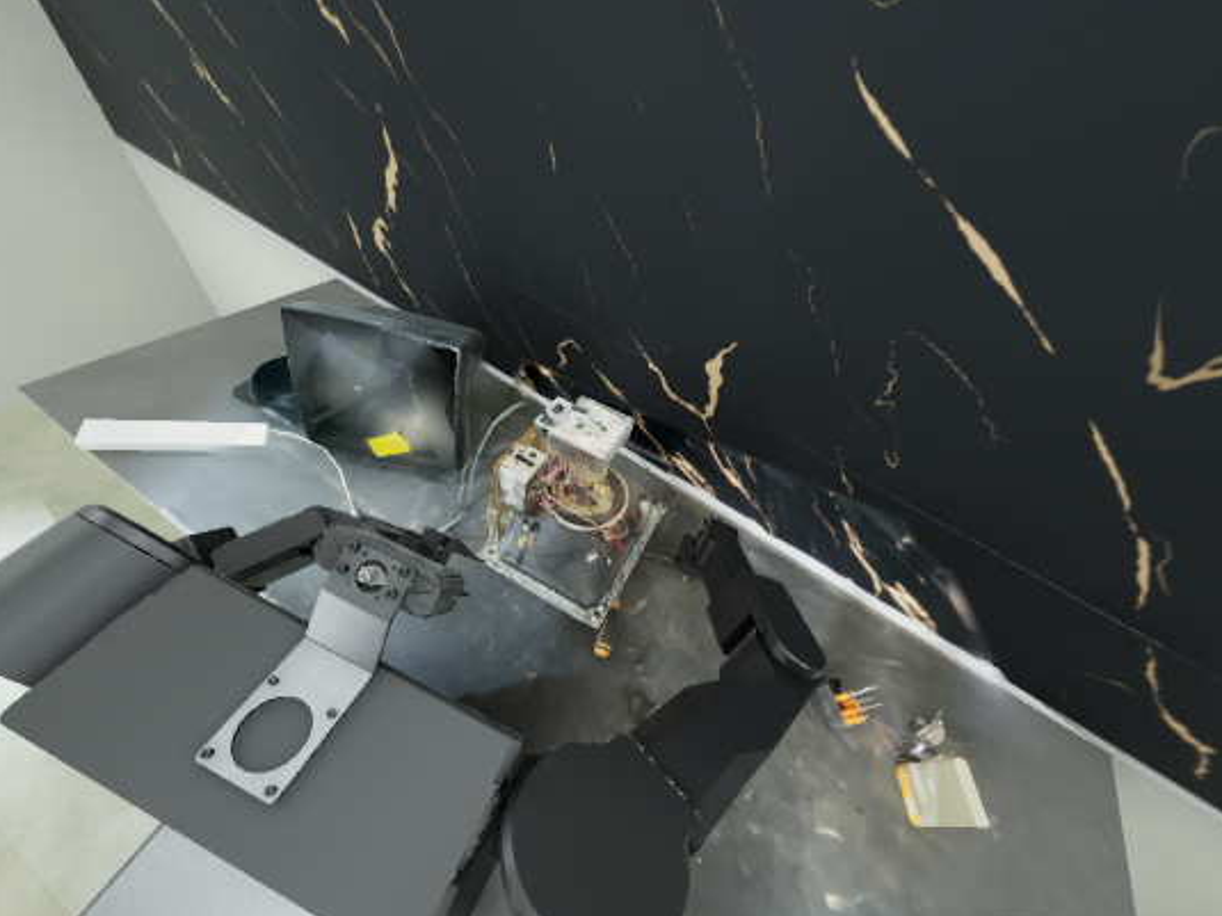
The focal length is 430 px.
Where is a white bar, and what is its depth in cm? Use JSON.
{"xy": [115, 439], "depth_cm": 88.2}
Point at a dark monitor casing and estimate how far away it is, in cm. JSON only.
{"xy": [384, 410], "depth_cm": 107.7}
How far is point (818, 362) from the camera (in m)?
0.748
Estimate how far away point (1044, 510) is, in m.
0.702
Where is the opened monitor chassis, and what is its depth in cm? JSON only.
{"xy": [556, 579], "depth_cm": 82.5}
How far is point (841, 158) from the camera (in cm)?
57.2
